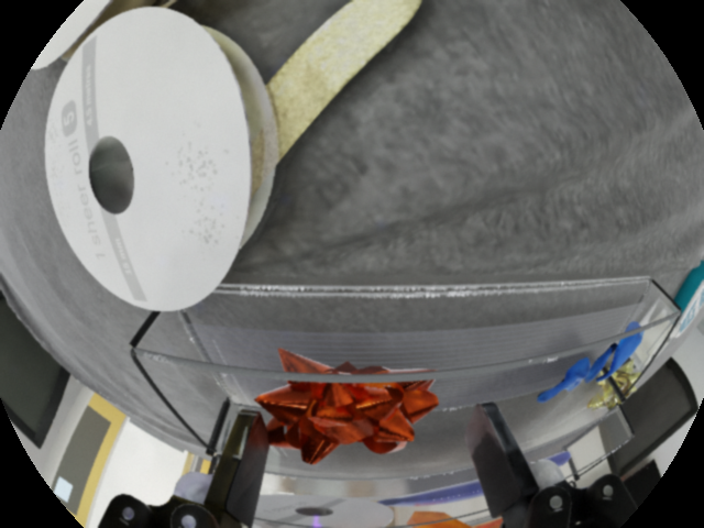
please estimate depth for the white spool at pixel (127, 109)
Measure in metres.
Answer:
Estimated at 0.034 metres.
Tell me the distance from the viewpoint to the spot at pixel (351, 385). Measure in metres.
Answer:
The camera is 0.069 metres from the spot at pixel (351, 385).
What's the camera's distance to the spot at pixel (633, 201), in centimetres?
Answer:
It's 5.9 centimetres away.
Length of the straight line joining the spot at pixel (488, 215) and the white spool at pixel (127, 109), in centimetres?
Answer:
Looks like 9.7 centimetres.
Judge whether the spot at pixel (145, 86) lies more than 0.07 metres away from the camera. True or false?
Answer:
False.
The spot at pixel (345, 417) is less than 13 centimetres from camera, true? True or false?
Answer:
True.
